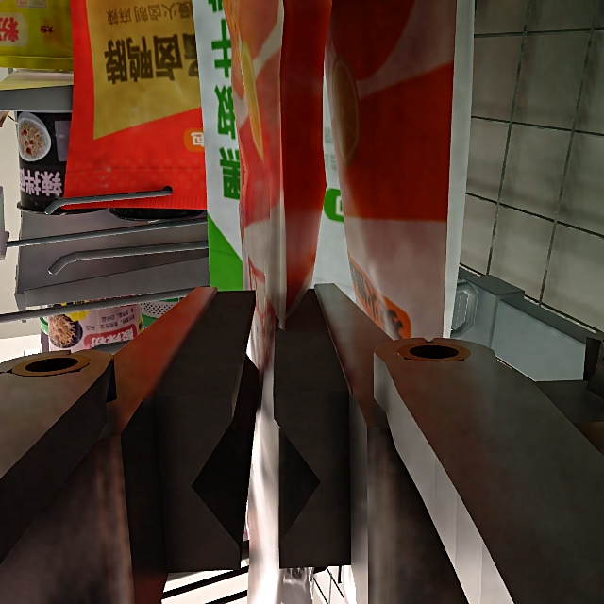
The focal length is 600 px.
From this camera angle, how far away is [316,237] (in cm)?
11.0

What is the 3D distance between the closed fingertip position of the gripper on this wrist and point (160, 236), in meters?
0.657

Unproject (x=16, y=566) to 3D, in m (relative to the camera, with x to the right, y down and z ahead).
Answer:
(-0.022, 0.021, 0.047)

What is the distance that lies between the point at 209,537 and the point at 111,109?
507 millimetres

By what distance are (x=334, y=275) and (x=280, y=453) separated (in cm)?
19.4

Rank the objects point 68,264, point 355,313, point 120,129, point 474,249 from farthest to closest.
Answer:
point 68,264 → point 120,129 → point 474,249 → point 355,313

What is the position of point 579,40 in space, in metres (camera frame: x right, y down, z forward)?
(0.150, -0.141, 0.325)

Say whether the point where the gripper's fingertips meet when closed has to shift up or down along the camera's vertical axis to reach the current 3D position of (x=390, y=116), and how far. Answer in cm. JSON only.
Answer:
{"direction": "up", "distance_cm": 3.8}

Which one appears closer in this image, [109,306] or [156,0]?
[109,306]

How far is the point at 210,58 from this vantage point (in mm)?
283

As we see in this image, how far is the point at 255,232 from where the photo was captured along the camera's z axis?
126 mm

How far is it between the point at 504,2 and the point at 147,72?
271mm

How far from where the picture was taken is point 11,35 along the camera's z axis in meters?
0.637

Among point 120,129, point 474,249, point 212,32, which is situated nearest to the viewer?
point 212,32

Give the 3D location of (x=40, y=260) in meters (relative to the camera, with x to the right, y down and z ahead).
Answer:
(-0.281, -0.045, 0.645)

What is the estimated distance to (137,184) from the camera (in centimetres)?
52.7

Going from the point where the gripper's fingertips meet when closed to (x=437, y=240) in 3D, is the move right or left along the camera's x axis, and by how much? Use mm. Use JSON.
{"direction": "right", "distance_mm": 27}

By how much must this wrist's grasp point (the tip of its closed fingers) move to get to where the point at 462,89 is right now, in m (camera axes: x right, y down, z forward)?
(0.063, -0.081, 0.090)

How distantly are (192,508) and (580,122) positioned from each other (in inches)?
13.28

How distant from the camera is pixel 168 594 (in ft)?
1.599

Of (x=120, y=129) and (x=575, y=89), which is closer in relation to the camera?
(x=575, y=89)

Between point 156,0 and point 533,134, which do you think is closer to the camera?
point 533,134

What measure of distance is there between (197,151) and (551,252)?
29.3cm

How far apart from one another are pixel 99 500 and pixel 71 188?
541 millimetres

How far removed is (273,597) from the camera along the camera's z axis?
10.3 centimetres

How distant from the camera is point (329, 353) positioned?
72mm

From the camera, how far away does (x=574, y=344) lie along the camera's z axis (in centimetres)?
26.2
